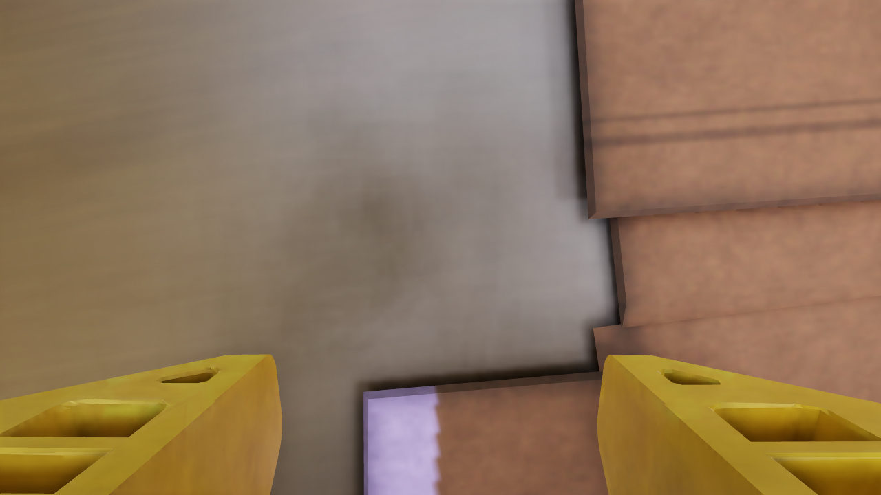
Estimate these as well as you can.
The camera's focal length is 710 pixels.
the surface at (261, 38) distance from lens - 14.9 centimeters
the surface at (432, 309) ahead of fingertips along the approach axis - 5.2 centimeters
the surface at (20, 38) horizontal offset from tool tip - 8.9 centimeters to the left
